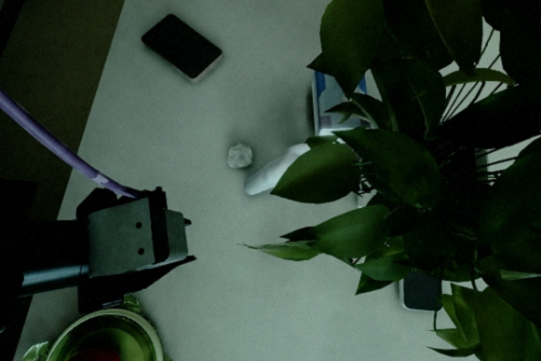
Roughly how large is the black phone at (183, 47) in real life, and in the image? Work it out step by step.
Physical span ≈ 14.5 cm
Edge pixels: (154, 25), (211, 69)
Apparent span = √((211 − 154)² + (69 − 25)²) = 72 px
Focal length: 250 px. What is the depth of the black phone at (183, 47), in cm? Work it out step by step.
Depth = focal length × physical span ÷ apparent span = 250 × 14.5 ÷ 72 = 50.3 cm
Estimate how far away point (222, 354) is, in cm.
36.5
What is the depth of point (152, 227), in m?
0.191
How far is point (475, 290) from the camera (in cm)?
15.9
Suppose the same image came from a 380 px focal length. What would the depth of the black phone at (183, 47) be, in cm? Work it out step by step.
Depth = focal length × physical span ÷ apparent span = 380 × 14.5 ÷ 72 = 76.5 cm
